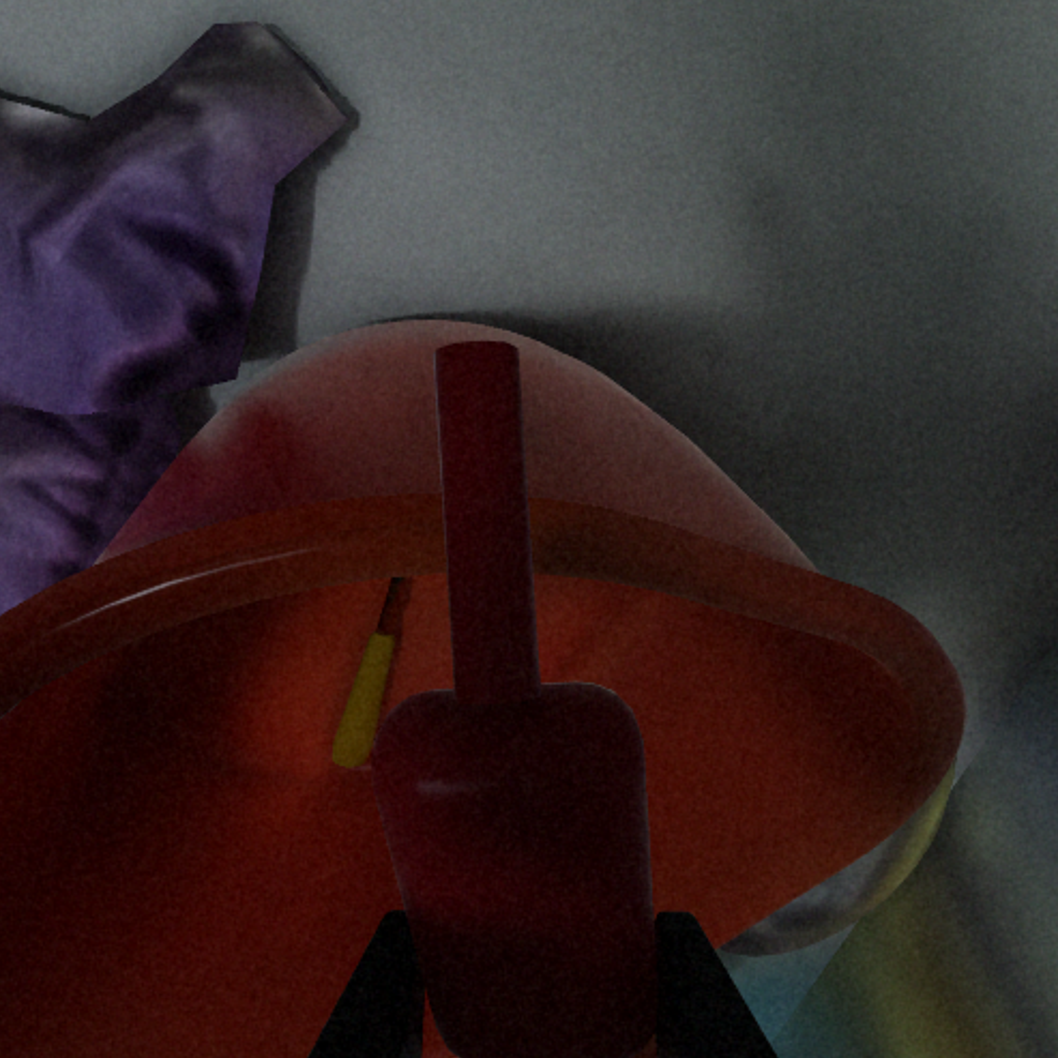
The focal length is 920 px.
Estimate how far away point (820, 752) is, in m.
0.25
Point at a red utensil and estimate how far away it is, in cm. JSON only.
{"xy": [565, 859], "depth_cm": 8.4}
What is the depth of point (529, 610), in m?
0.08
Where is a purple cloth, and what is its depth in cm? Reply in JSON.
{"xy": [104, 275], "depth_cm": 20.3}
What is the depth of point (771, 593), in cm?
14.9
